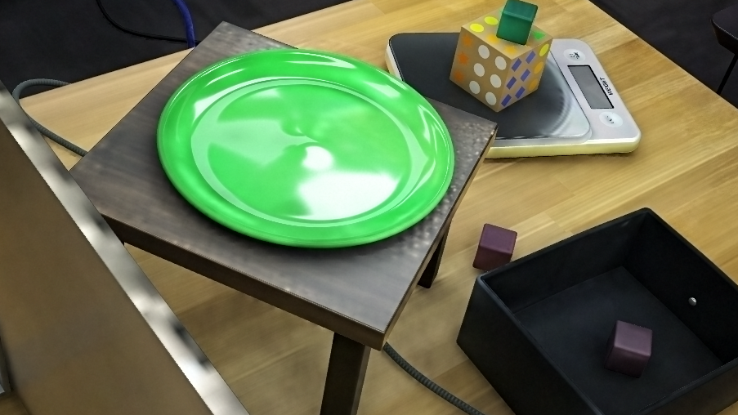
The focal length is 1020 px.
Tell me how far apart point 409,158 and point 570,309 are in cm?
19.8

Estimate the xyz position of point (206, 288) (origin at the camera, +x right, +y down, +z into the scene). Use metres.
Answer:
(-0.114, 0.057, 0.711)

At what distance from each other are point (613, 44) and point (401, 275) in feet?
1.784

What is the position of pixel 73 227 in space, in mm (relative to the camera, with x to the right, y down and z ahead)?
(-103, 7, 353)

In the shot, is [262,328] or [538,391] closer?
[538,391]

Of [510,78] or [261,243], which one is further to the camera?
[510,78]

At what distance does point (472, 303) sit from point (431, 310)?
0.203 ft

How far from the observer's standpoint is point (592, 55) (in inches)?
37.39

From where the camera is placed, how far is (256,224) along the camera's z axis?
0.551 metres

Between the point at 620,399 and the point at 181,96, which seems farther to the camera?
the point at 620,399

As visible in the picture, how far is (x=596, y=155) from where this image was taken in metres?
0.875

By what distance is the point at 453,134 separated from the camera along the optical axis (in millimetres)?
640

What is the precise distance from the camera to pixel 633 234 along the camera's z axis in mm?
745

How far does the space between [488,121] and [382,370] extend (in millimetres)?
181

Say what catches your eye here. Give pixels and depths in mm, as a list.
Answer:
- large wooden puzzle cube (476, 64): 848 mm
- green cube (523, 18): 816 mm
- black open box (526, 348): 630 mm
- green plate (243, 153): 591 mm
- purple cube (486, 259): 749 mm

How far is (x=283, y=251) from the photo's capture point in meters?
0.549

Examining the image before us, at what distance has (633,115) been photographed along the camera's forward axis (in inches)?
36.36

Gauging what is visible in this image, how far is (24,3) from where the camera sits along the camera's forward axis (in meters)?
2.129
